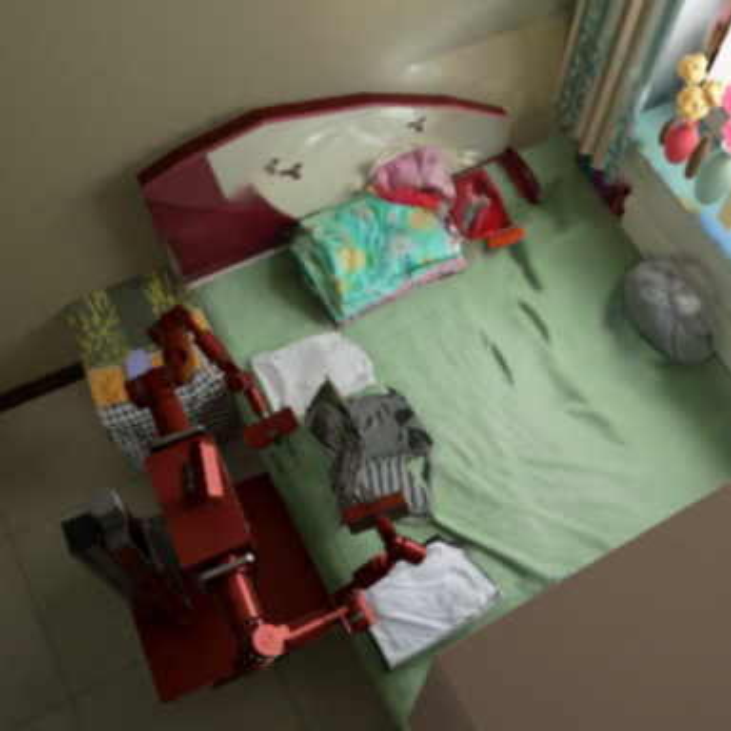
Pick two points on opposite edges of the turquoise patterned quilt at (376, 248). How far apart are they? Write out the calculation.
Real size: about 34.3 cm
Edges: (349, 200), (398, 287)
Apparent size = sqrt((398 - 349)^2 + (287 - 200)^2) = 100 px
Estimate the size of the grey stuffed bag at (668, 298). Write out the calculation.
Real size: about 33.0 cm
Edges: (668, 262), (668, 357)
Apparent size = 357 - 262 = 95 px
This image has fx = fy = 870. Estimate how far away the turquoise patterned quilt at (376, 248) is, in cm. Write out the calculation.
Depth = focal length * real size / apparent size = 870 * 34.3 / 100 = 298.4 cm
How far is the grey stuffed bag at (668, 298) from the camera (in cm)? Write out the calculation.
Depth = focal length * real size / apparent size = 870 * 33.0 / 95 = 302.2 cm
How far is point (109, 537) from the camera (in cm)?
196.6
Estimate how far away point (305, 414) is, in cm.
273.9
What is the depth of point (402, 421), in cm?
284.0
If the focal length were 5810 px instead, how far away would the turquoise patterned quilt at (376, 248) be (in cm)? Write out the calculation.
Depth = focal length * real size / apparent size = 5810 * 34.3 / 100 = 1992.8 cm
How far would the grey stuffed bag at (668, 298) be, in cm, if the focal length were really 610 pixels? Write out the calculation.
Depth = focal length * real size / apparent size = 610 * 33.0 / 95 = 211.9 cm
